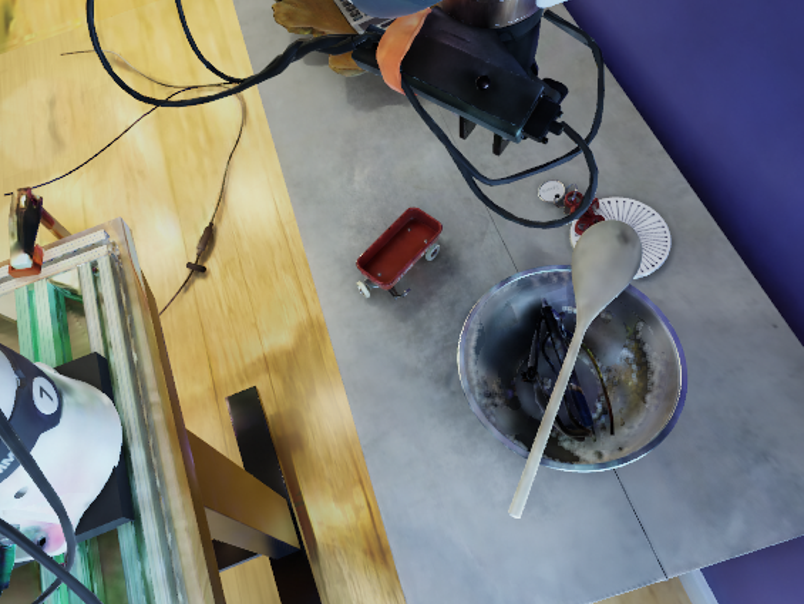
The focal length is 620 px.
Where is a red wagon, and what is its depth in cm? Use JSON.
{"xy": [402, 248], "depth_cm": 69.3}
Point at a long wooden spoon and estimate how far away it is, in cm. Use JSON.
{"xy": [602, 265], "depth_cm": 58.8}
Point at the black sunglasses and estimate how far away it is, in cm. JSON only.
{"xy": [541, 395], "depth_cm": 58.1}
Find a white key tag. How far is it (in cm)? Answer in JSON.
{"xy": [557, 191], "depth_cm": 72.0}
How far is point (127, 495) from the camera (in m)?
0.568
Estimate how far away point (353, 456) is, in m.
1.375
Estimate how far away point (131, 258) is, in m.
0.750
